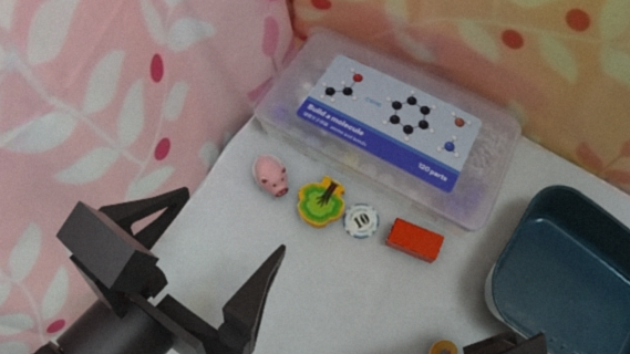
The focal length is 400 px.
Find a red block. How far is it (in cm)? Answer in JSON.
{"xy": [414, 237], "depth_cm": 38.6}
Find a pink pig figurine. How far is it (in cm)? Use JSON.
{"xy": [271, 176], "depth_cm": 43.9}
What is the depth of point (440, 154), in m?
0.402
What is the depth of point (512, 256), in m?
0.376
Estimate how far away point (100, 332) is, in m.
0.191
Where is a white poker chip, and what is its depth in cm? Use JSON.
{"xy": [357, 218], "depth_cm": 42.6}
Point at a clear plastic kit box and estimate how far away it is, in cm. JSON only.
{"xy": [465, 151], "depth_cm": 40.0}
